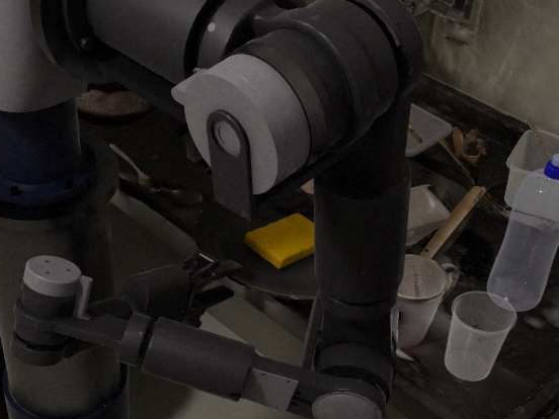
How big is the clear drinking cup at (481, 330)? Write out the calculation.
Real size: about 11.1 cm
Edges: (474, 381), (487, 291)
Size in pixels = sqrt((487 - 474)^2 + (381 - 291)^2) = 91 px
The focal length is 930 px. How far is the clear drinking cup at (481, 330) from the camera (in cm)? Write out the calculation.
Depth = focal length * real size / size in pixels = 930 * 11.1 / 91 = 113.4 cm
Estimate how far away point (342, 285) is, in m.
0.841
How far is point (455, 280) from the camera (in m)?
1.193
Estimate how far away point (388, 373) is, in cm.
93.3
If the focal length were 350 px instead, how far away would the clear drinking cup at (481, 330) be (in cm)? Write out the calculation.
Depth = focal length * real size / size in pixels = 350 * 11.1 / 91 = 42.7 cm
